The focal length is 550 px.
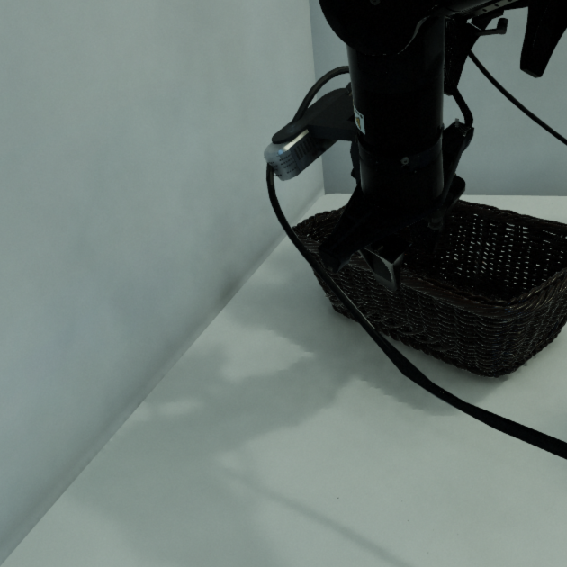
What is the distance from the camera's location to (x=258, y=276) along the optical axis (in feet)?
2.49

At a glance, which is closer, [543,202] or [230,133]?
[230,133]

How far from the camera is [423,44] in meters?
0.30

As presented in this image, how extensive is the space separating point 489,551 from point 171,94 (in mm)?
507

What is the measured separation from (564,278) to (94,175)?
1.320 ft

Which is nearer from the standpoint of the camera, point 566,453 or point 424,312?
point 566,453

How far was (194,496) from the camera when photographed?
0.42 m

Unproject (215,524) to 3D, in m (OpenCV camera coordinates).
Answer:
(-0.048, 0.173, 0.394)

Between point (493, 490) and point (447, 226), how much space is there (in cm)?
35.2

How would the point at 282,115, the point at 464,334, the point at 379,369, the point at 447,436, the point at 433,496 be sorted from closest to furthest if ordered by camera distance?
the point at 433,496
the point at 447,436
the point at 464,334
the point at 379,369
the point at 282,115

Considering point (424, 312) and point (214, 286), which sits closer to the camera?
point (424, 312)

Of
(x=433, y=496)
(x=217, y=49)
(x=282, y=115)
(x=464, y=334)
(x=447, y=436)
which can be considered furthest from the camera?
(x=282, y=115)

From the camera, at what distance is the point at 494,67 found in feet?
2.98

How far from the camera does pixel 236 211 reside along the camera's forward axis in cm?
74.2

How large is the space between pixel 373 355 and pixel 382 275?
0.13 meters

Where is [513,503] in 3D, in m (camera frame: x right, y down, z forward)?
(0.163, 0.157, 0.368)

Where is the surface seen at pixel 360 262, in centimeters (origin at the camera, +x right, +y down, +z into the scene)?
(7.4, -1.9, 52.0)

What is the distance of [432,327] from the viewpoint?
501 millimetres

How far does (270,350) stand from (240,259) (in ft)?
0.67

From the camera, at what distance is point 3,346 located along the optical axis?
409 millimetres

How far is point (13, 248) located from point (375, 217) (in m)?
0.26

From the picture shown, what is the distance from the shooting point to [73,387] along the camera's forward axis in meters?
0.47

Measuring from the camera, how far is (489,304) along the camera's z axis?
427 mm
